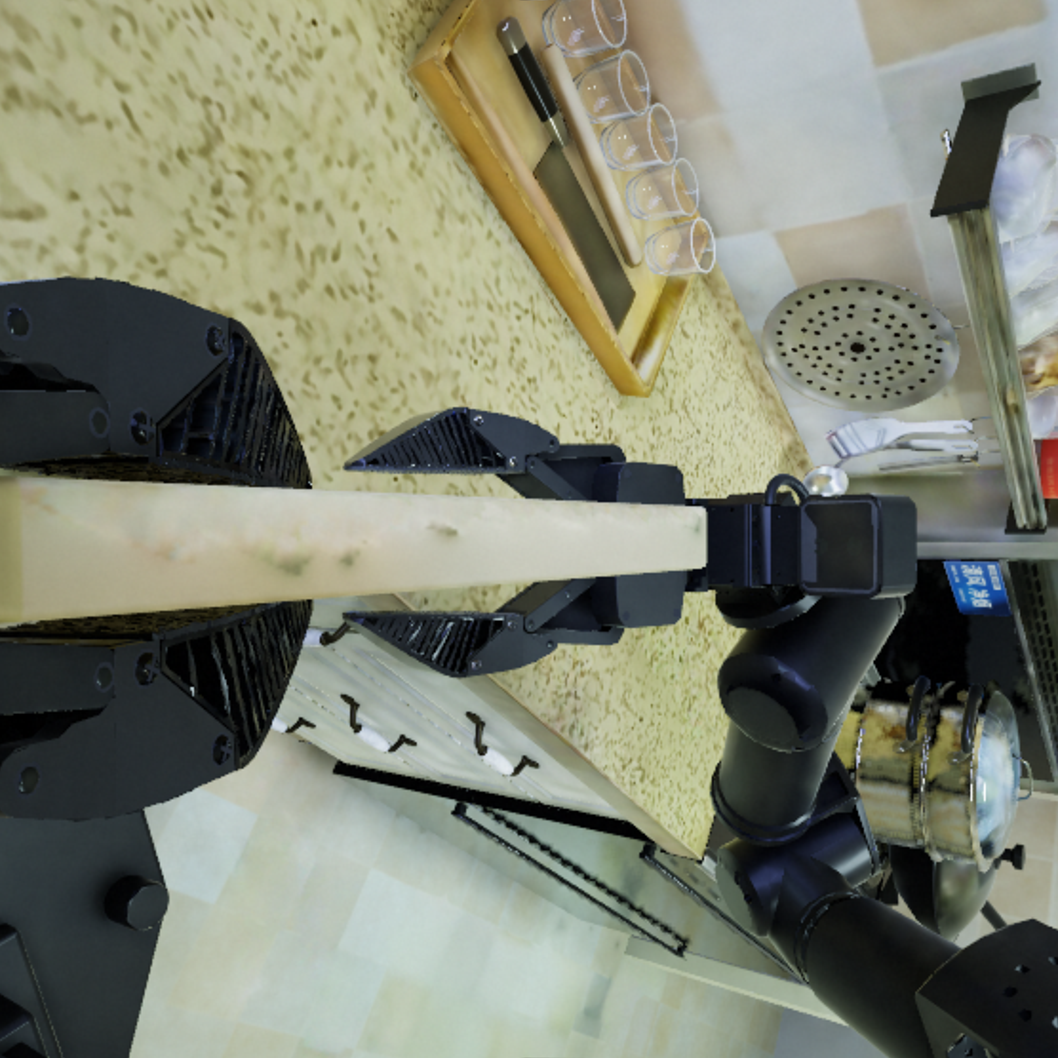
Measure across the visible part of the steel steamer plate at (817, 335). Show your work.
Physical size ≈ 23.1 cm
Opposite edges: (763, 345), (958, 345)
Size in pixels = 958 - 763 = 195 px
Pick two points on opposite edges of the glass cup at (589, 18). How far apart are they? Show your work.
Physical size ≈ 7.8 cm
Opposite edges: (543, 34), (623, 7)
Size in pixels = √((623 - 543)² + (34 - 7)²) = 84 px
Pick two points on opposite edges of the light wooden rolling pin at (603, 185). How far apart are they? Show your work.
Physical size ≈ 21.6 cm
Opposite edges: (547, 46), (636, 266)
Size in pixels = √((636 - 547)² + (266 - 46)²) = 237 px
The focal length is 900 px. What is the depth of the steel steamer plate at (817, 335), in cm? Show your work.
Distance from the camera = focal length × physical size / size in pixels = 900 × 23.1 / 195 = 106.6 cm
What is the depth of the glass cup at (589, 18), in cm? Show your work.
Distance from the camera = focal length × physical size / size in pixels = 900 × 7.8 / 84 = 83.6 cm
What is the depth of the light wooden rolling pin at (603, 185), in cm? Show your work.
Distance from the camera = focal length × physical size / size in pixels = 900 × 21.6 / 237 = 82.0 cm
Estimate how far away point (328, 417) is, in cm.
63.3
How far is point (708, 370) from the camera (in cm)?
112.4
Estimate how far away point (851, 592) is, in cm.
40.3
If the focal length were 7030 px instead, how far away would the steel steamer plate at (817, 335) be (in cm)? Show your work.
Distance from the camera = focal length × physical size / size in pixels = 7030 × 23.1 / 195 = 832.8 cm
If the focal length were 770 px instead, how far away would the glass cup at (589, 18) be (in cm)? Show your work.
Distance from the camera = focal length × physical size / size in pixels = 770 × 7.8 / 84 = 71.5 cm
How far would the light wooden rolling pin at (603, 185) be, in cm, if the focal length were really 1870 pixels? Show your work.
Distance from the camera = focal length × physical size / size in pixels = 1870 × 21.6 / 237 = 170.4 cm
